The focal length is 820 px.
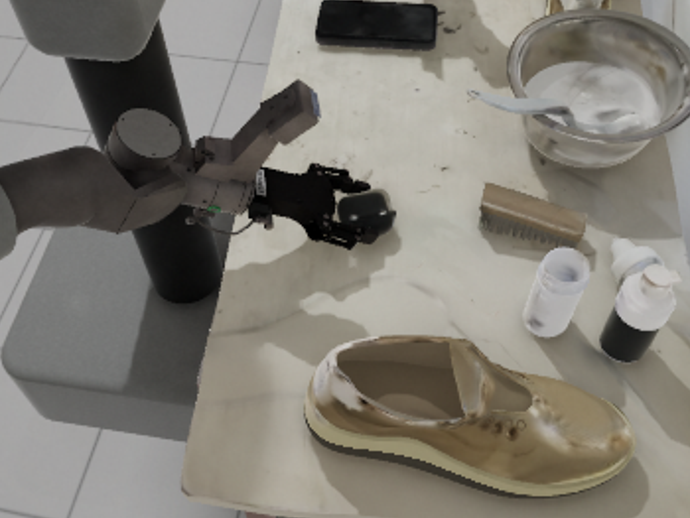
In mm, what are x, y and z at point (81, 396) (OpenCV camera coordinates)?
(-451, 235, 1412)

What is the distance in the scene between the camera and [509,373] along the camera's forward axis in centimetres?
74.2

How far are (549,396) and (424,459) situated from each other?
4.88 inches

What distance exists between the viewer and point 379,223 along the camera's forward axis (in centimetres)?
90.0

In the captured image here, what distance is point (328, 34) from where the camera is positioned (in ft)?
3.566

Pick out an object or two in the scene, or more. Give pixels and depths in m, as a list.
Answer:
- wooden scrub brush [537, 225]: 0.896 m
- white bottle [549, 288]: 0.787 m
- steel bowl [643, 65]: 1.001 m
- tan shoe [468, 438]: 0.721 m

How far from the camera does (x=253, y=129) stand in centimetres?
77.9

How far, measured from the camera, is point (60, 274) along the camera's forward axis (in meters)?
1.489

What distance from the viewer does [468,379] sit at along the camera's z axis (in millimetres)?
709

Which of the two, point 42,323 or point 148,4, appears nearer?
point 148,4

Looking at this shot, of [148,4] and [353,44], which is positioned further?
[353,44]

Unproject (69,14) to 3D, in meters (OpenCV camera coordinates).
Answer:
(-0.302, -0.267, 0.865)

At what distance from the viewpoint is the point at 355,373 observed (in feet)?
2.575

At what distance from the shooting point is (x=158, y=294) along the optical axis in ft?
4.795

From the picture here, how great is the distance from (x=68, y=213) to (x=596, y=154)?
1.895 feet

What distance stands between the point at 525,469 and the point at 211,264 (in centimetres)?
79.3

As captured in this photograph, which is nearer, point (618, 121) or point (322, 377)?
point (322, 377)

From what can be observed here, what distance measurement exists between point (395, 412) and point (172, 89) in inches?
22.62
